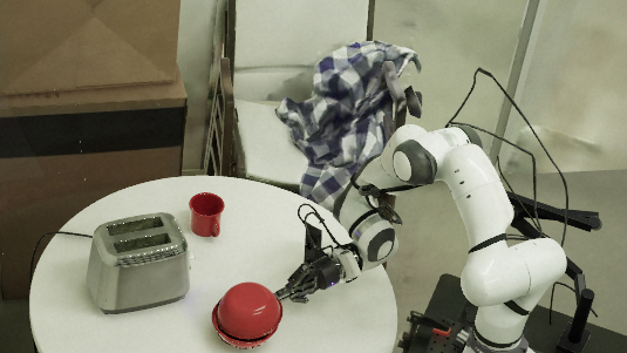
Input: Does the red bowl seen at (240, 313) sit beyond the 9 m mark from the camera?
Output: no
Input: Which is closer: the point at (524, 223), the point at (27, 92)?
Output: the point at (524, 223)
Input: Let me check the distance from the red mug seen at (209, 226) to the red bowl seen at (240, 313).
Output: approx. 0.39 m
Input: What is the Euclidean distance between the point at (27, 92) and the silver toaster seen at (138, 276)?
Output: approx. 0.87 m
Input: The silver toaster seen at (138, 276) — depth?
Output: approx. 3.63 m
